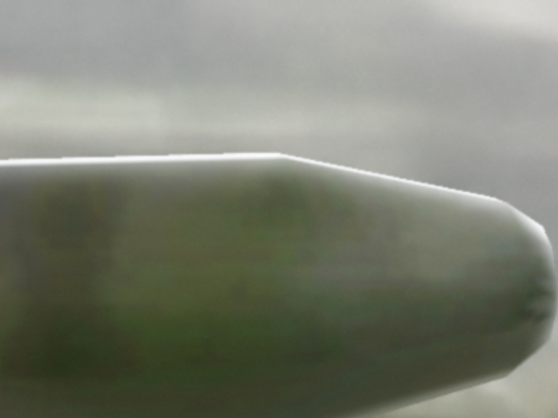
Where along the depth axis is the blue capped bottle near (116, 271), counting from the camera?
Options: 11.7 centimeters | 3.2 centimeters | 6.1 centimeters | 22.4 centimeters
22.4 centimeters

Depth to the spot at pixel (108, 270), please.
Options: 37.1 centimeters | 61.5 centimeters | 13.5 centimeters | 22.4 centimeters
22.4 centimeters

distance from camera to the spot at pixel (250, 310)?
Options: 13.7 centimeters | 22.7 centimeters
22.7 centimeters

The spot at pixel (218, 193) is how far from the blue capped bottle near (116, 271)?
1.8 centimeters.

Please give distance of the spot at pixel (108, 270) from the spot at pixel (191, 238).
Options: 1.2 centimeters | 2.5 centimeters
1.2 centimeters

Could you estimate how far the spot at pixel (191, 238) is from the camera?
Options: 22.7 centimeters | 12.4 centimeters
22.7 centimeters

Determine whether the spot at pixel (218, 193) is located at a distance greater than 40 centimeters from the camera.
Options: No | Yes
No

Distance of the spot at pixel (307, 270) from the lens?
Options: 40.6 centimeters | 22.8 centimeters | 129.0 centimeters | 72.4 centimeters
22.8 centimeters

